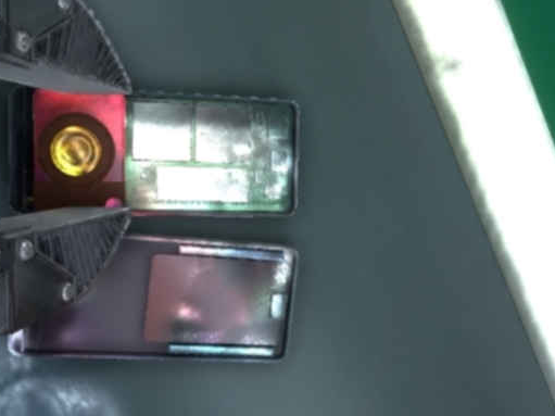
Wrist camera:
How do I reposition the tool tip sideways and up or down so it's aimed at the opened phone case at (216, 156)? No need to be exact. Answer in a sentence.
Lining up the fingers on the opened phone case at (216, 156) means moving them 0.04m right and 0.00m down.

The opened phone case at (216, 156) — how far ahead of the fingertips along the approach axis? No need to be exact. Answer in a sentence.
The remaining forward travel before the fingers are even with the opened phone case at (216, 156) is 0.02m.

